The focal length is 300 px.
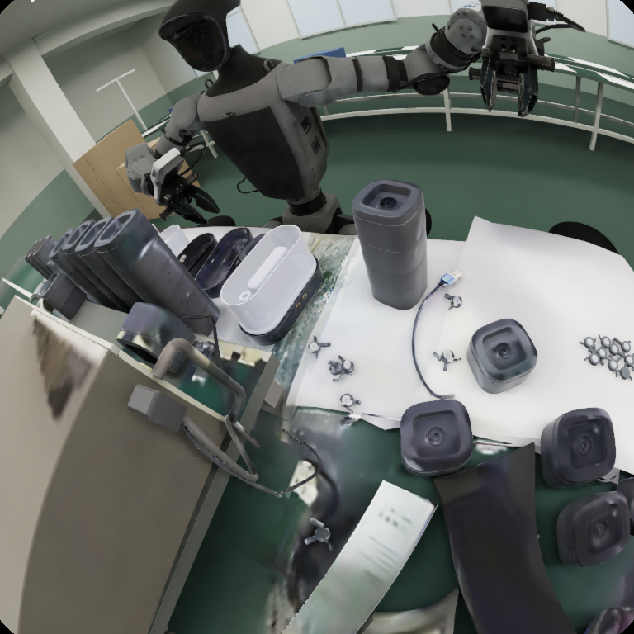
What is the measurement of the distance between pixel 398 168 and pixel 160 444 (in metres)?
2.311

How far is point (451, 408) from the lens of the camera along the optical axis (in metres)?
0.297

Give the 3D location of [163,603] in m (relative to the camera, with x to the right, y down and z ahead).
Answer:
(-0.159, 0.295, 0.182)

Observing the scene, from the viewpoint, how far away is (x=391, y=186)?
0.346 meters

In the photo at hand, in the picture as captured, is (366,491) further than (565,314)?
No

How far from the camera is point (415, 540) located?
22.9 centimetres

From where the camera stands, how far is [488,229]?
0.483m

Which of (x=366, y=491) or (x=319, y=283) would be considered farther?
(x=319, y=283)

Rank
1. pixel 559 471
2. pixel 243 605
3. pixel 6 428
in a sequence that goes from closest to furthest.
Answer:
pixel 6 428 < pixel 559 471 < pixel 243 605

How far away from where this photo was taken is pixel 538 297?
0.376m

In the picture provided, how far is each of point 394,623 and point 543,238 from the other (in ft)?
2.057

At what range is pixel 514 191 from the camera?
5.123 feet

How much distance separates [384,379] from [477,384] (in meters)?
0.124

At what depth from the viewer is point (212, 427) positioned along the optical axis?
24.4cm

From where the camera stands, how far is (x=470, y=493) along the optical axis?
25.3cm

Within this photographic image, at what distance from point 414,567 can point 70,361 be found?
1.260 ft

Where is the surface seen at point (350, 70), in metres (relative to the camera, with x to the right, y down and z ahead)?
(0.050, -0.371, 0.348)

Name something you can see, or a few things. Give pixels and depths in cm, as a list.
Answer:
- dark grey container (162, 291): 42.0 cm
- black strip (499, 586): 15.6 cm
- white oval tank (275, 265): 44.7 cm
- dark rounded-square block (566, 455): 21.6 cm
- white rectangular strip (325, 610): 20.4 cm
